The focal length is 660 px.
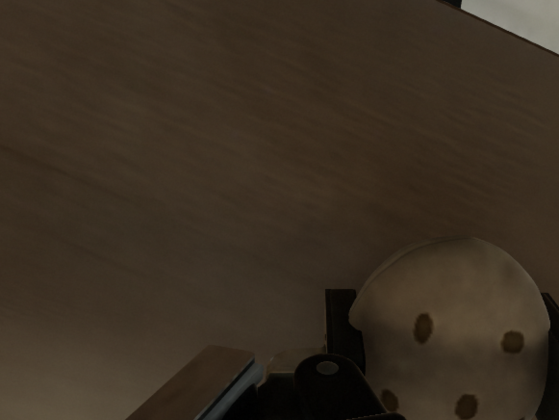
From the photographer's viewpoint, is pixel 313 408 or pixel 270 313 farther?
pixel 270 313

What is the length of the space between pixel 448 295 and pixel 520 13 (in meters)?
0.797

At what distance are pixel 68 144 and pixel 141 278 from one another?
4.2cm

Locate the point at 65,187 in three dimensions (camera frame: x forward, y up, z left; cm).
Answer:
(18.6, 0.6, 5.8)

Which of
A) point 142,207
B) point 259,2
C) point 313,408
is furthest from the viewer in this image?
point 142,207

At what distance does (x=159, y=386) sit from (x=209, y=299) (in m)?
0.036

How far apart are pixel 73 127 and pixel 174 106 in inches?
1.08

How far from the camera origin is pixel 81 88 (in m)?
0.177

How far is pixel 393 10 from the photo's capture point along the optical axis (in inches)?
6.53

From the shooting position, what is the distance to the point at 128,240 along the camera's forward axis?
0.191m

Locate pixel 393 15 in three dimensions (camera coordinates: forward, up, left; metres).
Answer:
(0.166, 0.048, -0.028)

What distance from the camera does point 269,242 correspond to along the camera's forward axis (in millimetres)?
189

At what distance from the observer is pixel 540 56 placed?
0.550 feet

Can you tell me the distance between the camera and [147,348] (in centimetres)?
20.3

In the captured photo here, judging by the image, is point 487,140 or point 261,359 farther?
point 261,359

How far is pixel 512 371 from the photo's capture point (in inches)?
5.01

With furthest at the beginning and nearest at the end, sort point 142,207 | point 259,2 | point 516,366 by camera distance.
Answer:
point 142,207, point 259,2, point 516,366

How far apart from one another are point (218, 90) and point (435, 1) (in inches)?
2.32

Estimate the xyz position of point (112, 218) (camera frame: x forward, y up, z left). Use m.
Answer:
(0.189, -0.003, 0.046)

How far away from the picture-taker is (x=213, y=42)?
0.171m

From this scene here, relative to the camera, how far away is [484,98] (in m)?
0.172

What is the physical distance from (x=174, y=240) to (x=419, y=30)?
0.088 metres

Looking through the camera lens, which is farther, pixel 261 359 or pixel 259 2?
pixel 261 359
